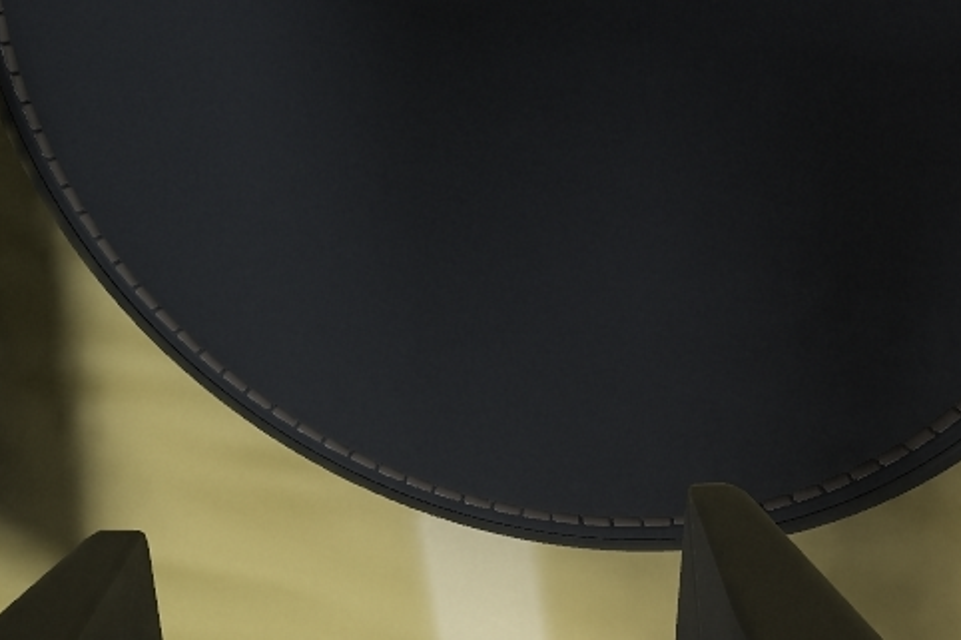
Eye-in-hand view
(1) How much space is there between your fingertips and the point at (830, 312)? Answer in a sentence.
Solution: The point at (830, 312) is 58 mm away.
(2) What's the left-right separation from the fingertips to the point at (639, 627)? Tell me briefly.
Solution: 20 mm to the right, roughly.
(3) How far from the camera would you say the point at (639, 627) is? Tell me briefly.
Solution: Around 168 mm.
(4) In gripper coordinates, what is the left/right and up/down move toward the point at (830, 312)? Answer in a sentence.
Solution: Go 35 mm to the right and 11 mm down.
